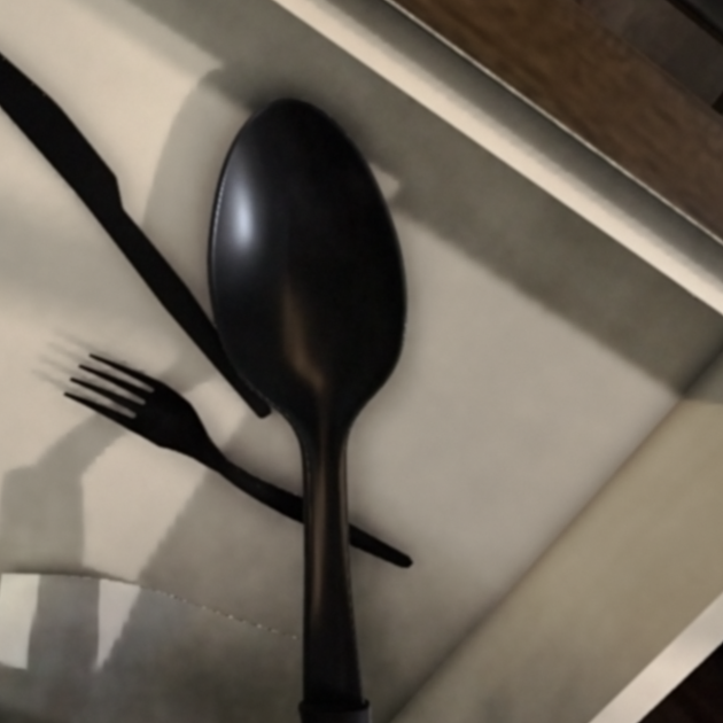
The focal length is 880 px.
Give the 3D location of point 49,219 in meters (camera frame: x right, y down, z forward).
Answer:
(-0.104, -0.047, 0.293)

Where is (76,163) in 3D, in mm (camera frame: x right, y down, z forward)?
(-91, -63, 283)

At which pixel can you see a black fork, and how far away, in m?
(175, 428), 0.320 m

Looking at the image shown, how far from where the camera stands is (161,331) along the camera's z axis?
1.014 feet

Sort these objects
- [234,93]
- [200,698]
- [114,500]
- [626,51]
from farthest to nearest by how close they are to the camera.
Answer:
[200,698]
[114,500]
[234,93]
[626,51]

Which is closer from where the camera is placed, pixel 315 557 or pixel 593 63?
pixel 593 63

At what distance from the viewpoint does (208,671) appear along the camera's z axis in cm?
36.6

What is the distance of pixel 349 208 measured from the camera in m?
0.285

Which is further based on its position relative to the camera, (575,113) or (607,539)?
(607,539)

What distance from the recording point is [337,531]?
0.941 ft

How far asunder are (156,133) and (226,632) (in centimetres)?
20.0

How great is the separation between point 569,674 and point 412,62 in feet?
0.679

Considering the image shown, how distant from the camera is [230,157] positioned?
27.4 centimetres

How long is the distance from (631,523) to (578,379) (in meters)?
0.055

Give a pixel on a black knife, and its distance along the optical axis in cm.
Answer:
(62, 135), 28.0 cm

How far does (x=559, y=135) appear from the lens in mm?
204

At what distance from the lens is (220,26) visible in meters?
0.272

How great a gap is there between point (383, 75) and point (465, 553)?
0.689ft

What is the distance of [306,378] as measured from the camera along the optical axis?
300 mm
